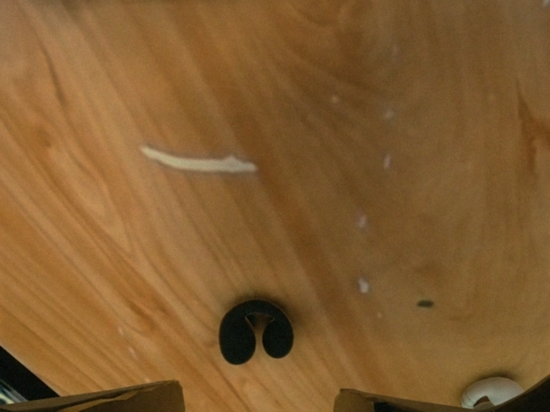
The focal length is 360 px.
<question>At what distance from the camera does the black wireless earbud at (233, 343) appear?
(a) 4.8 inches (b) 2.7 inches</question>
<answer>a</answer>
<question>How far does the spot at (269, 75) lie from the point of view of this shot?
(a) 8.3 inches (b) 2.6 inches (c) 3.8 inches (d) 5.6 inches</question>
<answer>c</answer>
<question>Based on this photo, what's the distance between the spot at (31, 71) and the black wireless earbud at (233, 343)?
(a) 7.7 inches (b) 4.0 inches (c) 14.8 inches</question>
<answer>b</answer>
<question>In the actual world, the spot at (154, 110) is how far from the spot at (132, 222)?</question>
<answer>1.5 inches</answer>
<question>Give the 3D distance separating the spot at (248, 312) and the spot at (269, 75).
(a) 1.6 inches (b) 3.1 inches</question>
<answer>b</answer>
<question>What distance is there between the spot at (46, 115) and the spot at (445, 121)?
(a) 4.5 inches (b) 2.8 inches</question>
<answer>a</answer>
<question>The spot at (31, 71) and the spot at (132, 222): which is further from the camera?
(a) the spot at (31, 71) (b) the spot at (132, 222)</question>
<answer>b</answer>
